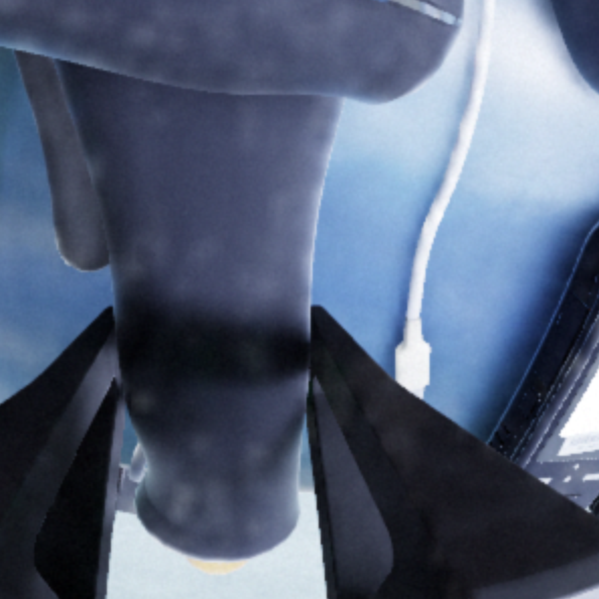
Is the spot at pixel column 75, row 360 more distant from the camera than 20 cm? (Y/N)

N.

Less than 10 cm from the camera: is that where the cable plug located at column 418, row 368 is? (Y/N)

N.

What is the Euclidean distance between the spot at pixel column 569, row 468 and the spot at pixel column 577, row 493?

2.1 cm.

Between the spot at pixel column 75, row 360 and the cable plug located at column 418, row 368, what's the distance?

11.9 cm.

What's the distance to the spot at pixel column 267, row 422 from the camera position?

10.1 cm.

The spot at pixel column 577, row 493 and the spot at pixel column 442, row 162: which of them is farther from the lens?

The spot at pixel column 577, row 493.

